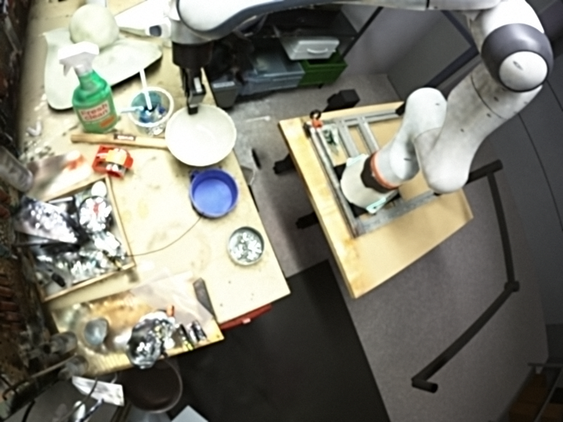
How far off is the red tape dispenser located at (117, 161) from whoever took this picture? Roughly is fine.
Around 54 cm.

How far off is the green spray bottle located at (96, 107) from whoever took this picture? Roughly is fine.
Around 50 cm.

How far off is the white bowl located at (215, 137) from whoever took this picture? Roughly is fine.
Around 60 cm.

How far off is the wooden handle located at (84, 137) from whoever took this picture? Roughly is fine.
Around 56 cm.

